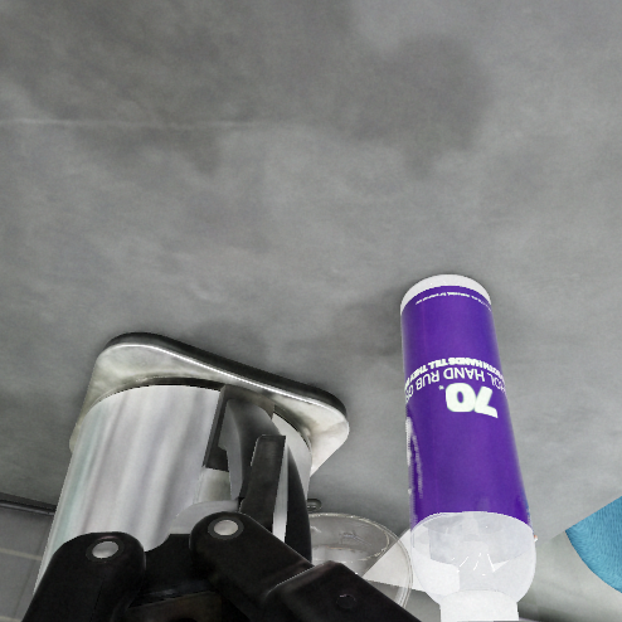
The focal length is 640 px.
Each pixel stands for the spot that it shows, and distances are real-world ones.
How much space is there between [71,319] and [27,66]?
6.10 inches

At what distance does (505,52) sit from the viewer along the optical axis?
0.805 ft

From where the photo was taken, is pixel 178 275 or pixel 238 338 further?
pixel 238 338

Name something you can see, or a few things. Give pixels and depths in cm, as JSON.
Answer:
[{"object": "black cable", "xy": [15, 506], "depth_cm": 52.4}, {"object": "purple bottle", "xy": [463, 411], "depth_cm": 26.6}]

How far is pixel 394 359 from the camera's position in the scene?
37.9 cm

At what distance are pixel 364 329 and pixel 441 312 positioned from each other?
0.065 m

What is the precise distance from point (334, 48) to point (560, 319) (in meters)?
0.193

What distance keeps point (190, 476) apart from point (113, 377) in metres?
0.089

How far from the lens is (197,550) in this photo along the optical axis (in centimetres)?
10.1

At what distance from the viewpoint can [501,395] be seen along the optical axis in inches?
11.03

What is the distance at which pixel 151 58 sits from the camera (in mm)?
256

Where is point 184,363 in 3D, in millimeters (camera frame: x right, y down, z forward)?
(-74, 31, 373)

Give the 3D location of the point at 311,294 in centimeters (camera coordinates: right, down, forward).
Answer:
(0.0, -0.9, 34.5)

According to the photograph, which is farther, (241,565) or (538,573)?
(538,573)

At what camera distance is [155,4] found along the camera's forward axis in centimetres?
24.1

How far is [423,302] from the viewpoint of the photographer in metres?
0.317

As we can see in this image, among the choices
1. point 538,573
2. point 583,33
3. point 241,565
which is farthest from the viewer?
point 538,573

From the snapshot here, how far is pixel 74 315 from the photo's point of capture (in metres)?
0.370
